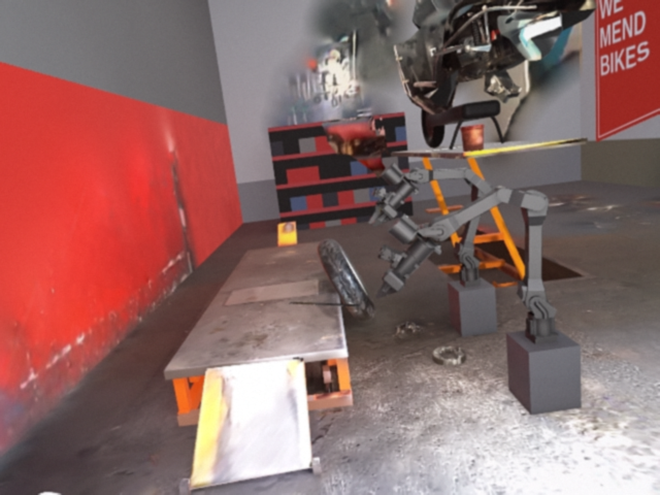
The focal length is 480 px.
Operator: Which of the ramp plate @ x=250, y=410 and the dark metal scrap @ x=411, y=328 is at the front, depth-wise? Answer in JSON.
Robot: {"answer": "ramp plate"}
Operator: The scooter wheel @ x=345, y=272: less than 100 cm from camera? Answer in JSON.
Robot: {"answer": false}
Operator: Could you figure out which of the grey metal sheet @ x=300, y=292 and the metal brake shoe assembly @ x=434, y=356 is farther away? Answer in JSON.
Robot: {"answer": "grey metal sheet"}
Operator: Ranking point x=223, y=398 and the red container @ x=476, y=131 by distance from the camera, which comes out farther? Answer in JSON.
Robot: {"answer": "red container @ x=476, y=131"}
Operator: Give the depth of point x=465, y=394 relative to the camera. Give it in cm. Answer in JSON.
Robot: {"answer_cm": 144}
